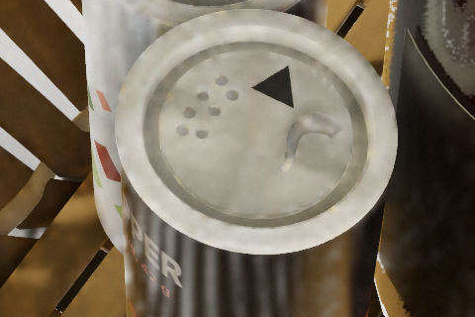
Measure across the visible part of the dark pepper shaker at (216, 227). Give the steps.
Real size ≈ 3.9 cm
Endpoints: (122, 227), (381, 227)
Size in pixels = 381 − 122 = 259 px
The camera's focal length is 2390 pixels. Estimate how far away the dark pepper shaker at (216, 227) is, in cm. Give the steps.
Depth = focal length × real size ÷ size in pixels = 2390 × 3.9 ÷ 259 = 36.0 cm
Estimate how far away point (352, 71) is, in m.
0.358
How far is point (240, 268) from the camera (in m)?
0.351
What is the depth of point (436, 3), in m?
0.333
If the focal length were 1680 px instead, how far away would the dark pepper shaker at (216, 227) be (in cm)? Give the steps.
Depth = focal length × real size ÷ size in pixels = 1680 × 3.9 ÷ 259 = 25.3 cm
